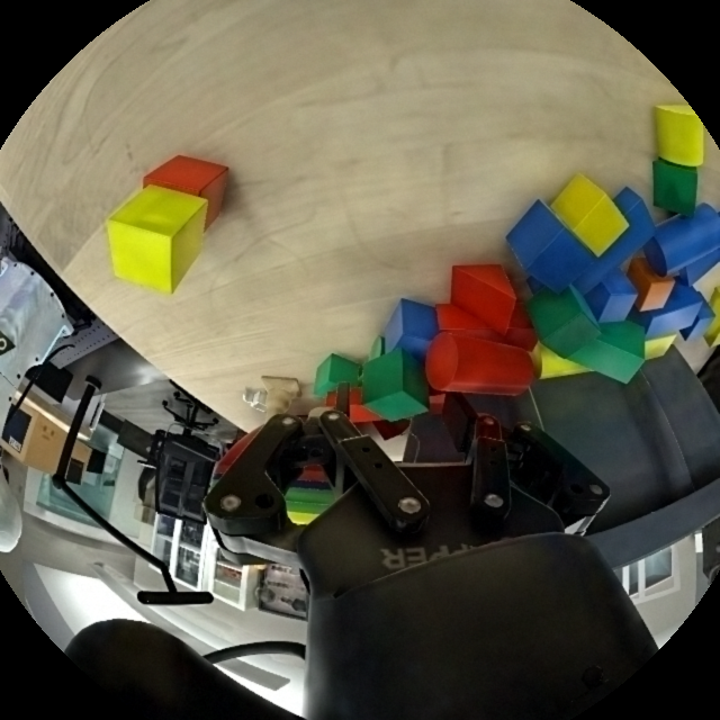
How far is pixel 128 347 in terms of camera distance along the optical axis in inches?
16.38

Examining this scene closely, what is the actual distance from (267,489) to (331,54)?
0.154m

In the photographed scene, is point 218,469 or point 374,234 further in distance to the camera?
point 218,469

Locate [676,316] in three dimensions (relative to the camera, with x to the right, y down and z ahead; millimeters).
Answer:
(223, -31, 111)

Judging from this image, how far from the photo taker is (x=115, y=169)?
91mm

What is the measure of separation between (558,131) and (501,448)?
0.139 metres

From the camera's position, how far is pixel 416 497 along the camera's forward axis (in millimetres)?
71

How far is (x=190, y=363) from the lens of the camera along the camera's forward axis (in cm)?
24.8

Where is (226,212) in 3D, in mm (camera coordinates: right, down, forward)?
(-69, -77, 124)

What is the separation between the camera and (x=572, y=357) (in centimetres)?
15.8

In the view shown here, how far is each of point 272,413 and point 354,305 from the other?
0.129m

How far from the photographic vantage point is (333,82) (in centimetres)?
7.4

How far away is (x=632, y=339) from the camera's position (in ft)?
0.405

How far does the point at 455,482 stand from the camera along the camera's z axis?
0.087 meters

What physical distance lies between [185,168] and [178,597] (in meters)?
0.710

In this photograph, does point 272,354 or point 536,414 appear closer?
point 536,414

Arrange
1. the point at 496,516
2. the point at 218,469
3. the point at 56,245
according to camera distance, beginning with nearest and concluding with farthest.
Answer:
the point at 496,516 → the point at 56,245 → the point at 218,469
